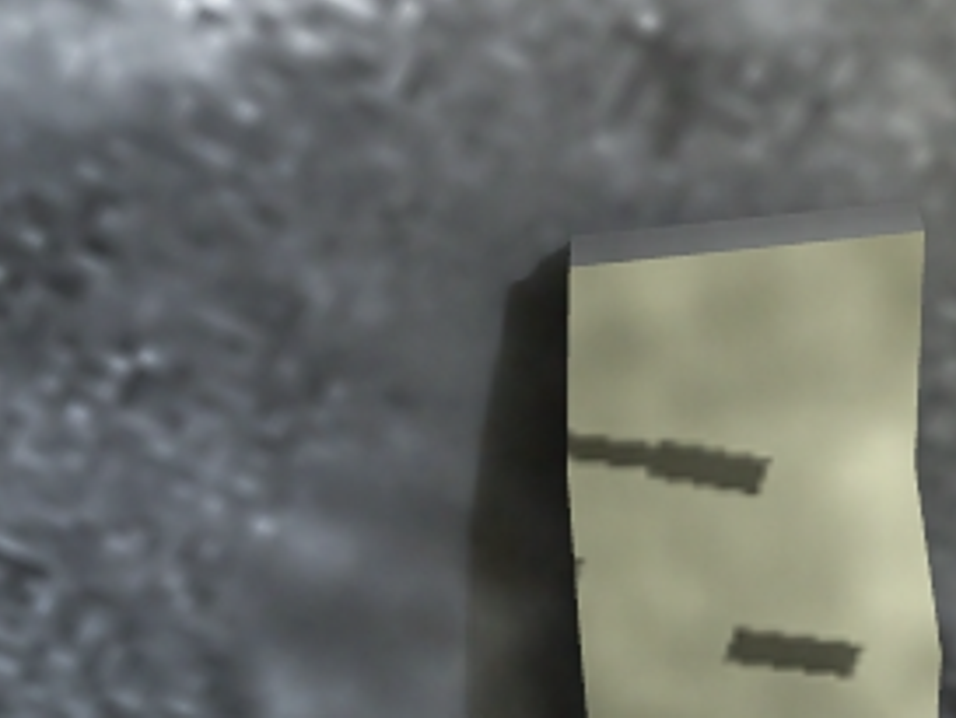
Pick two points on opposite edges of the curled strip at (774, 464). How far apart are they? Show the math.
Real size ≈ 1.6 cm
Endpoints: (567, 473), (913, 459)
Apparent size = √((913 − 567)² + (473 − 459)²) = 346 px
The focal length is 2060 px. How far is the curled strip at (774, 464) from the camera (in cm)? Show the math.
Distance from the camera = focal length × real size ÷ apparent size = 2060 × 1.6 ÷ 346 = 9.5 cm
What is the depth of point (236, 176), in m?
0.092
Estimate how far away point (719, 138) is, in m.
0.091
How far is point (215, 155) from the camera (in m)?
0.092
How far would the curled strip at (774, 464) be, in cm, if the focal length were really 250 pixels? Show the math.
Distance from the camera = focal length × real size ÷ apparent size = 250 × 1.6 ÷ 346 = 1.2 cm
